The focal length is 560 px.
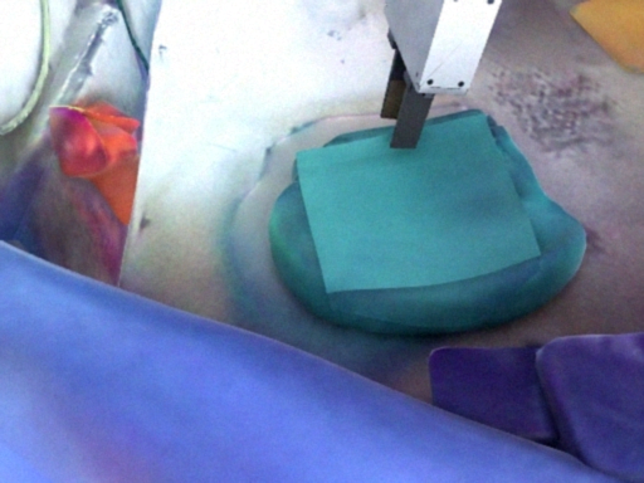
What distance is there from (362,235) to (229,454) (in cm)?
27.2

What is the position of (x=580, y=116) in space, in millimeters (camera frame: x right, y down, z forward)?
(309, -150, 666)

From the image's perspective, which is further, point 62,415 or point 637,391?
point 637,391

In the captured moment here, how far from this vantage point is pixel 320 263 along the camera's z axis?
0.508 meters

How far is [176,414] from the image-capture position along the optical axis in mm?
307

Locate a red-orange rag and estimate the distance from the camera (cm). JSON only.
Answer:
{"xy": [110, 152], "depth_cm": 69.0}

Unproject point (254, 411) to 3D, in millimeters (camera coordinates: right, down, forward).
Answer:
(-37, 94, 307)

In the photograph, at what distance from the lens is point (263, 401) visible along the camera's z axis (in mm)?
313

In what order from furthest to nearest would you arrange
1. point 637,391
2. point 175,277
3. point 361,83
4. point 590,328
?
point 361,83, point 175,277, point 590,328, point 637,391

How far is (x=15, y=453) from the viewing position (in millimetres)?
336

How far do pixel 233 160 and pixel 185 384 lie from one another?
403 mm

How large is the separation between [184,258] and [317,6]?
46.2cm

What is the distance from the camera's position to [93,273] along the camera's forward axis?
2.406 ft

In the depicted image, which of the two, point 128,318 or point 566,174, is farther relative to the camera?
point 566,174

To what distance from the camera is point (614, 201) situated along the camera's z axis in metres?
0.593

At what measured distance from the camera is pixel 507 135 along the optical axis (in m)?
0.583

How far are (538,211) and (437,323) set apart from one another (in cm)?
14.2

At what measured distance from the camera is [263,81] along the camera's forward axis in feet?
2.480
